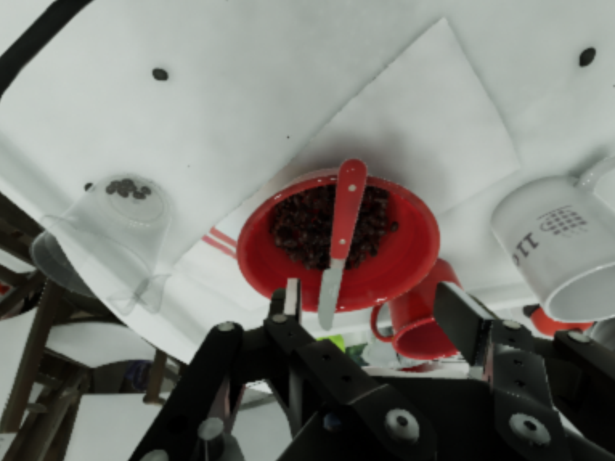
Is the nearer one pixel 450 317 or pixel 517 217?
pixel 450 317

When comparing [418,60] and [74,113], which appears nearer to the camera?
[418,60]

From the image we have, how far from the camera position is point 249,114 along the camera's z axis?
9.04 inches

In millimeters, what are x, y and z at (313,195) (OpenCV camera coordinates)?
(4, -30, 259)

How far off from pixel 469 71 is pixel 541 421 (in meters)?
0.212

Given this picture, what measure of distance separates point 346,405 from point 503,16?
23.7cm

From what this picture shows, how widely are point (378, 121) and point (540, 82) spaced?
112mm

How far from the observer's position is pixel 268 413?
1123 mm

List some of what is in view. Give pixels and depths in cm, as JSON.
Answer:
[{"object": "red bowl", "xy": [360, 286], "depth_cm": 31.3}, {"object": "clear container", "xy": [124, 252], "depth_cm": 27.9}, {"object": "white mug", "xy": [602, 270], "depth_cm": 27.1}, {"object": "knife", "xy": [341, 248], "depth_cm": 23.1}]

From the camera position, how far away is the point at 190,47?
0.197 m

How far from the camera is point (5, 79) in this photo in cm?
8.0

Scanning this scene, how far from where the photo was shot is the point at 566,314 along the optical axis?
263mm

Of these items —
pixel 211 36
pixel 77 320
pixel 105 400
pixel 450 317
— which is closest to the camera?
pixel 450 317

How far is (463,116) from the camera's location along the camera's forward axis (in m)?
0.231

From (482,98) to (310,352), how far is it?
0.726ft

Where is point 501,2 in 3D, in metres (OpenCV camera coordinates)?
(0.114, -0.136, 0.187)

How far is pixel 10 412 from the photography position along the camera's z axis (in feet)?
2.371

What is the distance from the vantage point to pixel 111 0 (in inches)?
7.05
